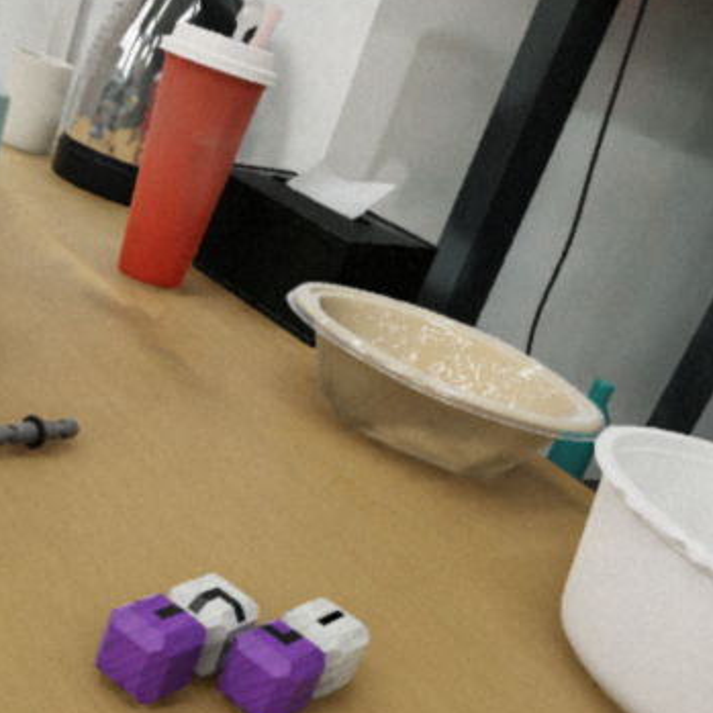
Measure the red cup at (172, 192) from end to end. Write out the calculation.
Real size ≈ 16.8 cm
Opposite edges: (142, 281), (216, 69)
Apparent size = sqrt((216 - 142)^2 + (281 - 69)^2) = 225 px
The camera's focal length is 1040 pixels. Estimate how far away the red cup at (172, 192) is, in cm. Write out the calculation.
Distance from the camera = focal length * real size / apparent size = 1040 * 16.8 / 225 = 77.7 cm
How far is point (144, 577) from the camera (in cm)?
43.3
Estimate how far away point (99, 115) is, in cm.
103.7
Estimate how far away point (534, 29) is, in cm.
96.9
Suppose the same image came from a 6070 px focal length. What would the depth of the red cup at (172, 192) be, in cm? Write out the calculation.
Distance from the camera = focal length * real size / apparent size = 6070 * 16.8 / 225 = 453.2 cm
